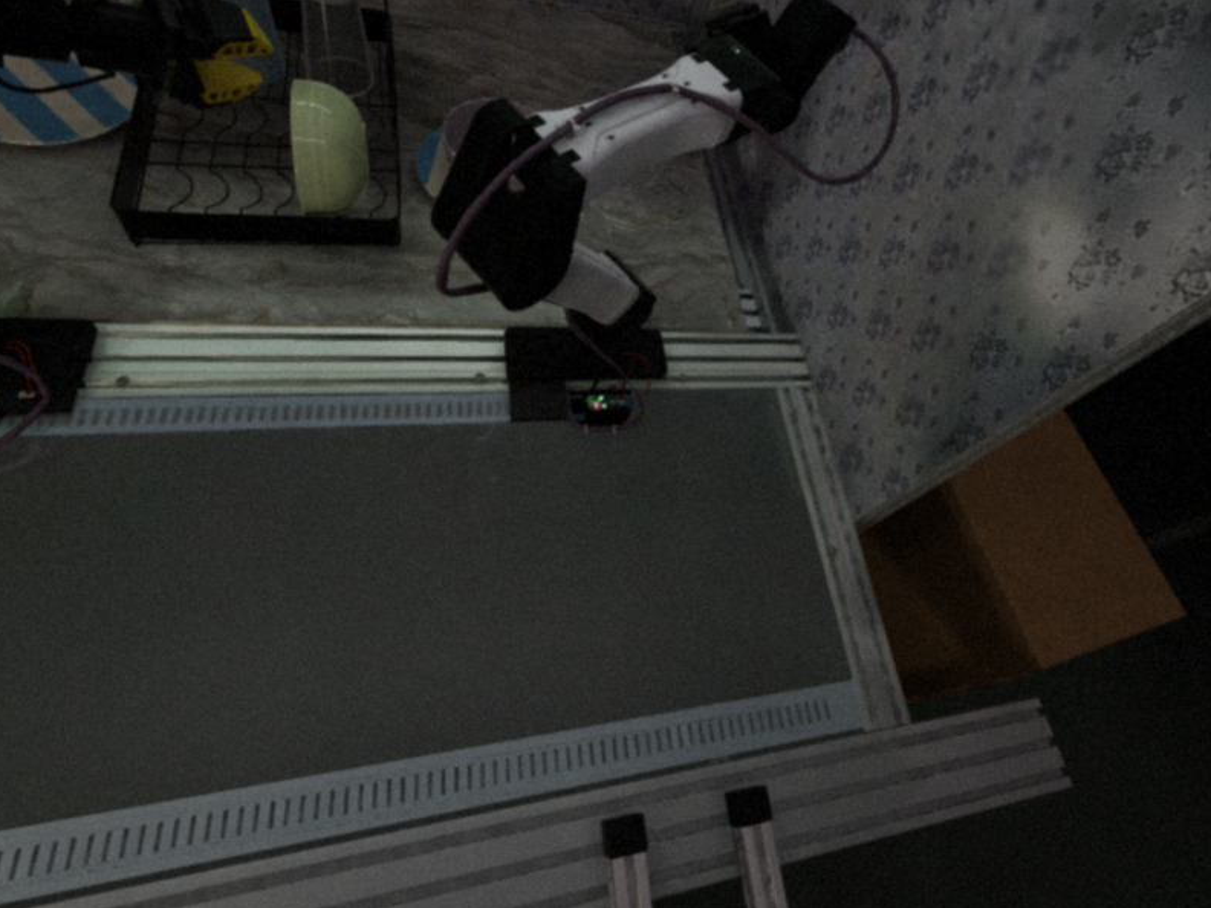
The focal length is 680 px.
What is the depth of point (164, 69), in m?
0.602
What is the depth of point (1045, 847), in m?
1.464
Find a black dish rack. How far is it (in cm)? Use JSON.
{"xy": [282, 16], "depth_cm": 96.5}
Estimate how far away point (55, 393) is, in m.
0.661
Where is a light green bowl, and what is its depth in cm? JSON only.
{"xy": [321, 185], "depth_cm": 75.0}
